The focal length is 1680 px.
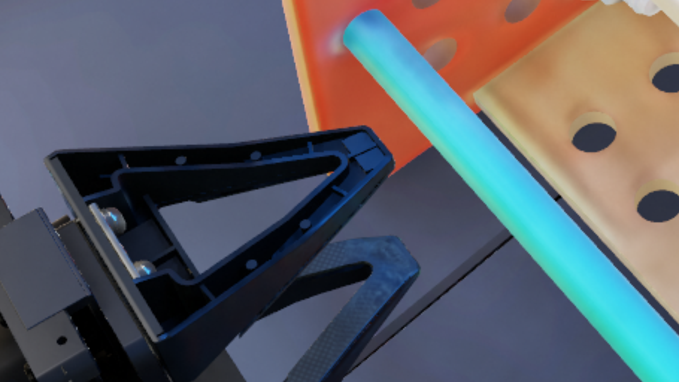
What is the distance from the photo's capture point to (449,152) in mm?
501

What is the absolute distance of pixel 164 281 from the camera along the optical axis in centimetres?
39.0

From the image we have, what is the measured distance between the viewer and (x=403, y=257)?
0.460m

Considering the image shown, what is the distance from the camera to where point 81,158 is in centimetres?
41.6

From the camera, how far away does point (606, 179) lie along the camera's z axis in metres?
0.570

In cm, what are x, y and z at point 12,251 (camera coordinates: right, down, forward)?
(-7.7, 1.4, 39.1)

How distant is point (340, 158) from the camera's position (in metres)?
0.420

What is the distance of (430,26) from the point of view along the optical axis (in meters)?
0.554

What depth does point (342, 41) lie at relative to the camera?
532 millimetres

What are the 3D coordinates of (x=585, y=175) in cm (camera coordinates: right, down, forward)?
(8.2, -0.5, 57.3)

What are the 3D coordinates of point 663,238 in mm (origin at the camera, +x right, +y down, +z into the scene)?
(105, 15, 556)

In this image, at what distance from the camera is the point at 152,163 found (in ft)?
1.387
